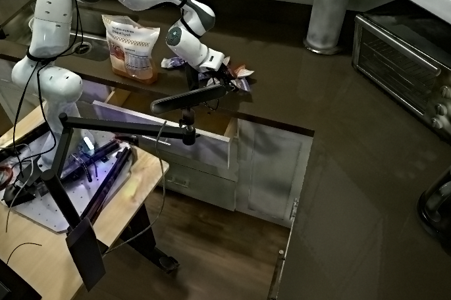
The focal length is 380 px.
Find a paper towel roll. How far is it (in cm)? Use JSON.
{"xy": [323, 39], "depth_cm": 159.6}
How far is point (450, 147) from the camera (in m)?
1.260
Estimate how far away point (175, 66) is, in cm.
164.9
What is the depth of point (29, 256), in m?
1.201
